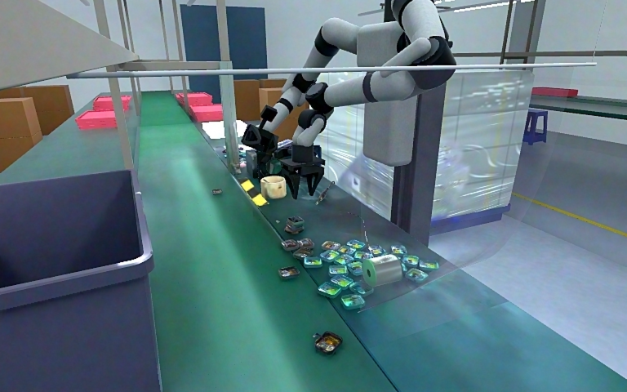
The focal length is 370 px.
(1) Between the beige round cup at pixel (275, 184) and the point at (166, 283), what's the distance? I need it in inches.
Solution: roughly 21.7 inches
(2) Tell me the distance from the camera to the beige round cup at pixel (275, 184). I need it in inches.
Solution: roughly 50.4 inches
(3) Order the point at (166, 283) and the point at (215, 229) by distance to the camera: which is closest?
Solution: the point at (166, 283)
(4) Please report the distance between the lens and the point at (225, 46). I need it in inches.
Solution: roughly 57.1 inches
(5) By how much does the camera's distance to the point at (106, 155) exceed its distance to the point at (251, 387)? I need it in inches.
Solution: roughly 52.8 inches
(6) From this vantage point, how far off is the point at (116, 133)? I need it in inches.
Solution: roughly 96.9 inches
